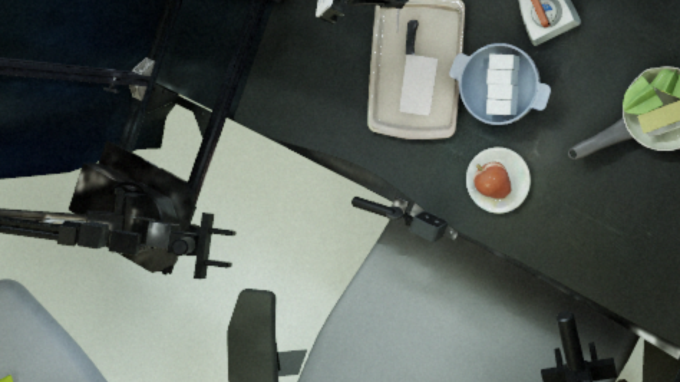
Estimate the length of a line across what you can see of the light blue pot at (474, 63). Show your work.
Physical size ≈ 12.2 cm
Opposite edges: (462, 100), (536, 64)
Size in pixels = √((536 - 462)² + (100 - 64)²) = 82 px
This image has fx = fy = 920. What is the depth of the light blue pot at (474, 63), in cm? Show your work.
Depth = focal length × physical size / size in pixels = 920 × 12.2 / 82 = 136.9 cm
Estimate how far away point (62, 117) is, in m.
1.560
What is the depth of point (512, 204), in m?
1.389
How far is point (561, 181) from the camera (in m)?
1.370
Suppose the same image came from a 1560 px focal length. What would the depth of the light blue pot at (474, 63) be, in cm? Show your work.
Depth = focal length × physical size / size in pixels = 1560 × 12.2 / 82 = 232.1 cm
